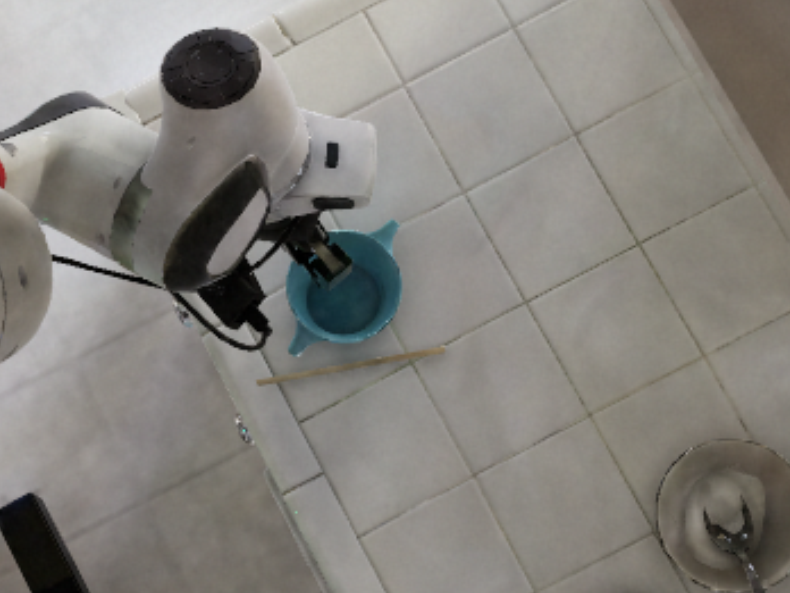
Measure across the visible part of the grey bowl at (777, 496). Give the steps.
Real size: about 12.6 cm
Opposite edges: (676, 459), (789, 572)
Size in the image = sqrt((789 - 676)^2 + (572 - 459)^2) = 160 px
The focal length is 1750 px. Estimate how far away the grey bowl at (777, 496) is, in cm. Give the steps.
Distance from the camera = focal length * real size / size in the image = 1750 * 12.6 / 160 = 137.8 cm
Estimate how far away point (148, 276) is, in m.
1.224
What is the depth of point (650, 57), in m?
1.551
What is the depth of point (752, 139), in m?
1.032
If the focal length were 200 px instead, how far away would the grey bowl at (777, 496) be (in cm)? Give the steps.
Distance from the camera = focal length * real size / size in the image = 200 * 12.6 / 160 = 15.8 cm
